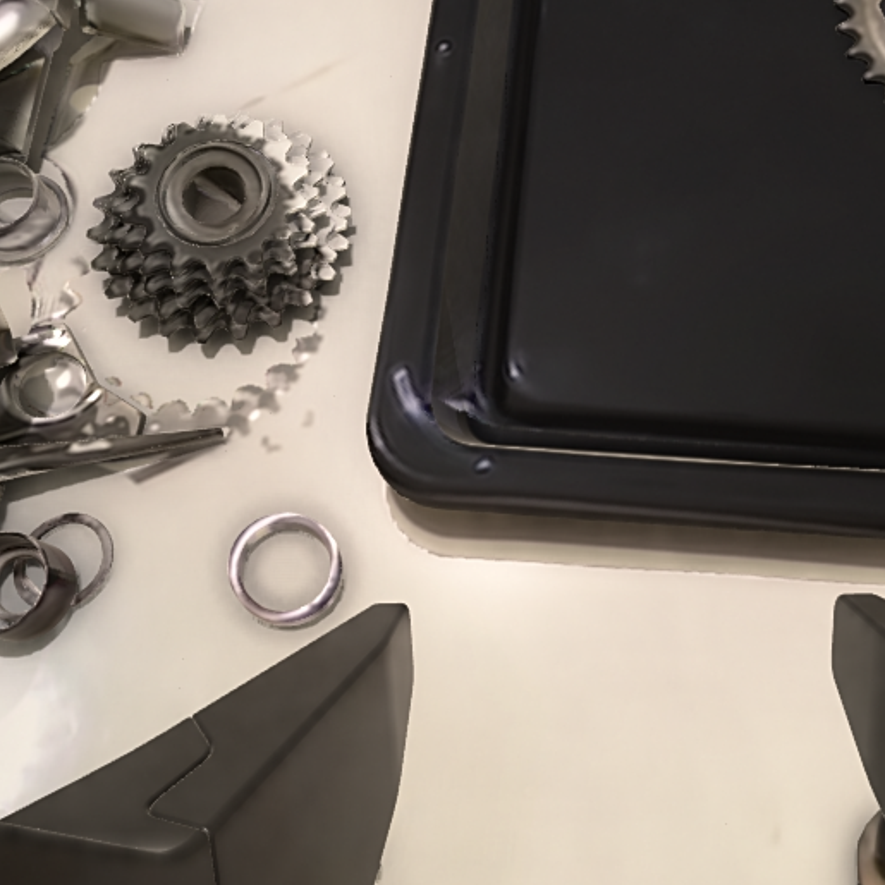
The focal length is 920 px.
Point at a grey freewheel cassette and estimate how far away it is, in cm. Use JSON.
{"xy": [263, 198], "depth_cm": 31.6}
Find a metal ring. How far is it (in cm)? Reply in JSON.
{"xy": [262, 530], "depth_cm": 30.3}
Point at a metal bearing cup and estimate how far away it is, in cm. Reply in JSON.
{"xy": [26, 626], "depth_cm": 28.4}
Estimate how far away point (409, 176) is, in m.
0.32
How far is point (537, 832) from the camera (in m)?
0.28
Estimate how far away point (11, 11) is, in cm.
33.2
